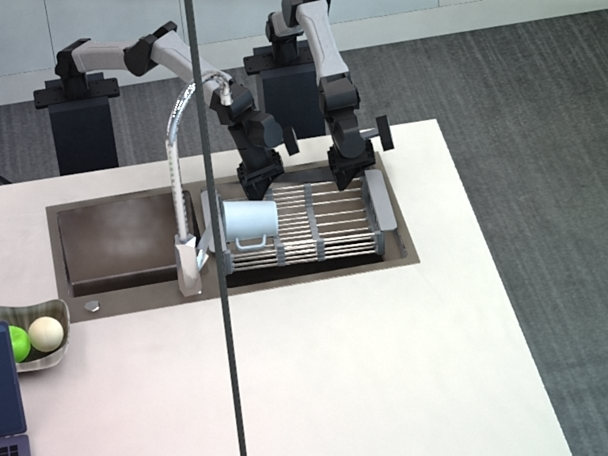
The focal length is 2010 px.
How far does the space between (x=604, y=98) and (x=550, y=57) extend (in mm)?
276

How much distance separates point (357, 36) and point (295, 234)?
1.842m

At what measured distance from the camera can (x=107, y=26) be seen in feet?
19.967

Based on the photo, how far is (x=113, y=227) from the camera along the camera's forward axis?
4438mm

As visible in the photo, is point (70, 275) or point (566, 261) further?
point (566, 261)

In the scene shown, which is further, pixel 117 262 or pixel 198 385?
pixel 117 262

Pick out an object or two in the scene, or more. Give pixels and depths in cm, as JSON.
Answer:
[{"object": "cream white fruit", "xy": [42, 332], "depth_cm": 395.6}, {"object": "chrome faucet", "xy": [188, 256], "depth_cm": 406.9}, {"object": "light blue container", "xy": [246, 226], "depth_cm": 430.6}, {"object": "grey dish rack", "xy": [380, 204], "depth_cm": 431.0}]

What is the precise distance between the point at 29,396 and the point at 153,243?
66.7 cm

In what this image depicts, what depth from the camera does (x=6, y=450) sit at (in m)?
3.779

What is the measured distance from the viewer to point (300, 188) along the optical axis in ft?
14.671

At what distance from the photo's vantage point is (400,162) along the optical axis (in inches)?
174.96

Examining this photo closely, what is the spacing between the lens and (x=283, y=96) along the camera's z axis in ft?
15.483

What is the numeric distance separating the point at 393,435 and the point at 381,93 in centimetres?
246.3

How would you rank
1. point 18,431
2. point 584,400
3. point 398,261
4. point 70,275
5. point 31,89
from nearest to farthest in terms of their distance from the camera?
point 18,431 < point 398,261 < point 70,275 < point 584,400 < point 31,89

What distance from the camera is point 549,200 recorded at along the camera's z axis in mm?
5610

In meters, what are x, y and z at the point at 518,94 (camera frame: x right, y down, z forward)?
(0.646, -0.401, 6.035)

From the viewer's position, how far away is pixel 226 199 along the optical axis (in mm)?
4401

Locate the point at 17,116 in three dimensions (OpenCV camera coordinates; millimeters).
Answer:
(-876, -340, 6128)
